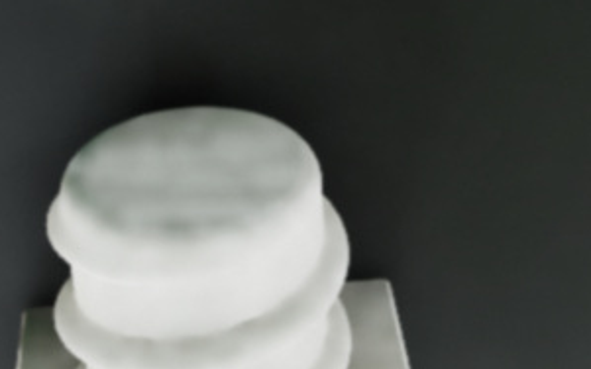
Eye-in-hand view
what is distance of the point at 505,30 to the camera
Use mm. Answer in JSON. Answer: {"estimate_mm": 116}
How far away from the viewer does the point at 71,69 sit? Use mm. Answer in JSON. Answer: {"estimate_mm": 114}
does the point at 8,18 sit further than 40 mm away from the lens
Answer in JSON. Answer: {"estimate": true}
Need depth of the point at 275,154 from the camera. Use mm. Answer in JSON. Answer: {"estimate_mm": 109}
